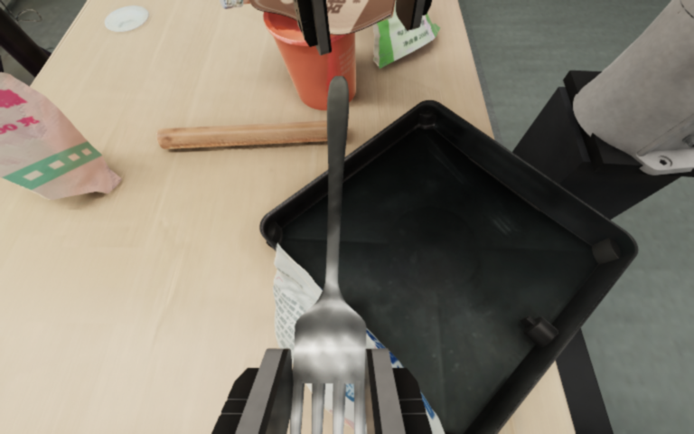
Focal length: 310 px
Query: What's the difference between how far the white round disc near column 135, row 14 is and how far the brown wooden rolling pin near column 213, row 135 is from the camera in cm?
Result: 16.1 cm
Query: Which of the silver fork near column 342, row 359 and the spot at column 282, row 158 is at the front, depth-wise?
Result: The silver fork near column 342, row 359
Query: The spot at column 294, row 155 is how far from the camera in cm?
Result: 41.4 cm
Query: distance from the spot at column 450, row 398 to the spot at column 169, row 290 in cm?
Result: 30.0 cm
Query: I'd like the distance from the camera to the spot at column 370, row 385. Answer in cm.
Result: 8.0 cm
